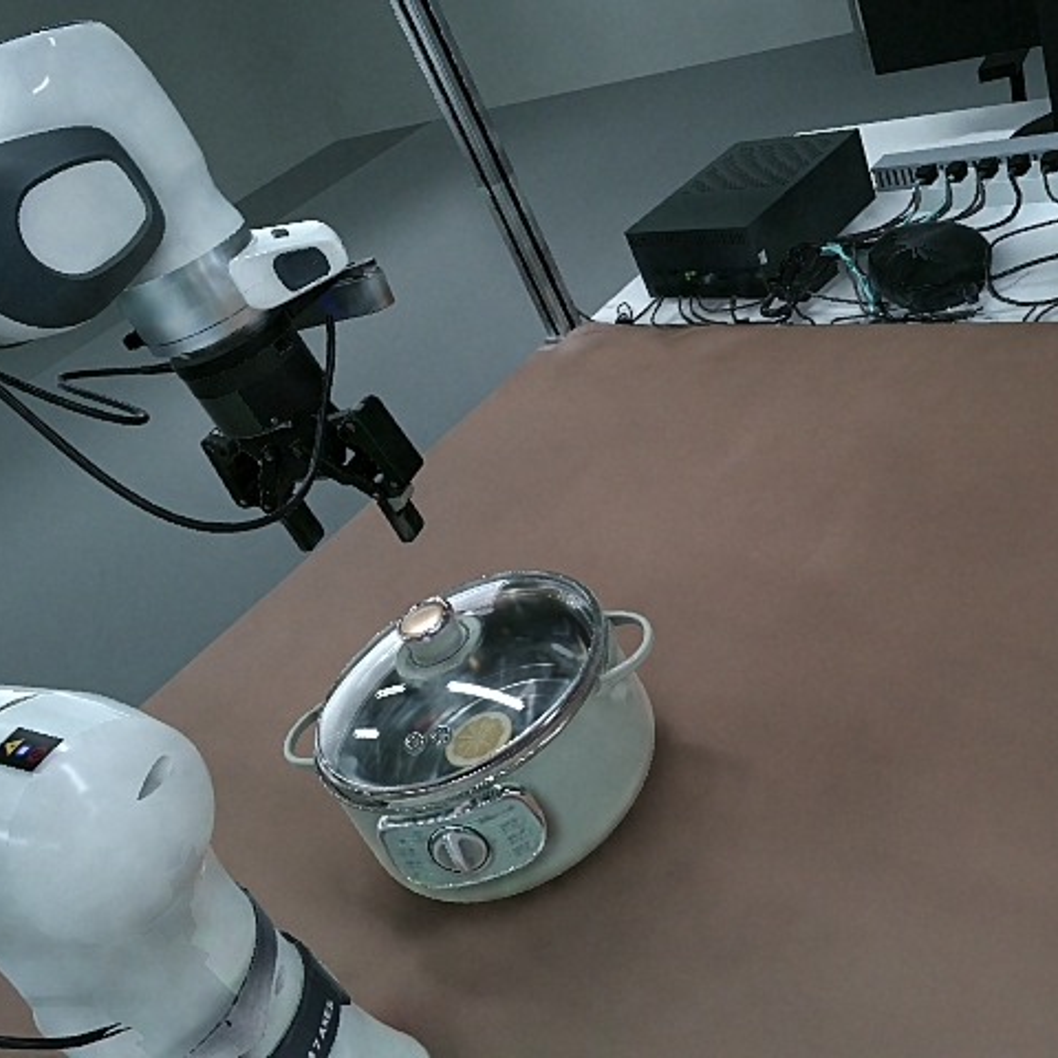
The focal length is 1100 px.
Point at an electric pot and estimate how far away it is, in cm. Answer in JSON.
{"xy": [419, 845], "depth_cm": 76.1}
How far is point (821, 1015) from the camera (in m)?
0.666
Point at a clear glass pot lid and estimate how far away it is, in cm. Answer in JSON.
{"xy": [525, 673], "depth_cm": 78.4}
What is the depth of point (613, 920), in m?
0.775
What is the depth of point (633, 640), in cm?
101.7
